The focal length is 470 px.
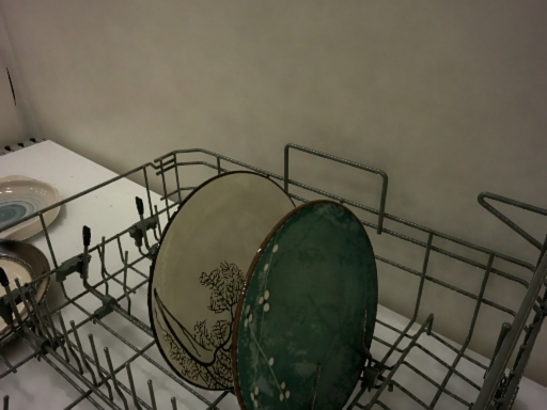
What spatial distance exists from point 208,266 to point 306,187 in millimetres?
179

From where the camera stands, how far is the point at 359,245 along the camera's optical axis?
479mm

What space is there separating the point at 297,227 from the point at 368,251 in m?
0.111

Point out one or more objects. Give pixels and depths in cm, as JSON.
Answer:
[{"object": "grey wire dish rack", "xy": [495, 379], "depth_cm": 24.1}]

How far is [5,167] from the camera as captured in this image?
988 mm

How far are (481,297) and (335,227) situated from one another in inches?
6.92

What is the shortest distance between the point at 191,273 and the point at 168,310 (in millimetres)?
41

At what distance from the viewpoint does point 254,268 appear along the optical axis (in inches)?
13.88

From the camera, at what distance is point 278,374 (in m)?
0.412

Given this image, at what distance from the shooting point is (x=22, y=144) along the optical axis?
110.6 centimetres

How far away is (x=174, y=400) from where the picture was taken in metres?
0.368

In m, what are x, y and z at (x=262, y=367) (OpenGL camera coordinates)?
(-0.009, -0.135, -0.394)

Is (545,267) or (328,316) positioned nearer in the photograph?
(545,267)

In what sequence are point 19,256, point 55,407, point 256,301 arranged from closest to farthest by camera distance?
1. point 256,301
2. point 55,407
3. point 19,256

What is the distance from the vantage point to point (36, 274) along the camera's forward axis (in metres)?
0.649

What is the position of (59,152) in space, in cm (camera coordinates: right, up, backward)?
(-47.2, 11.7, -104.6)

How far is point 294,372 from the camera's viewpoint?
431mm

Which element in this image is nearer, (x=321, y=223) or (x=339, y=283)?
(x=321, y=223)
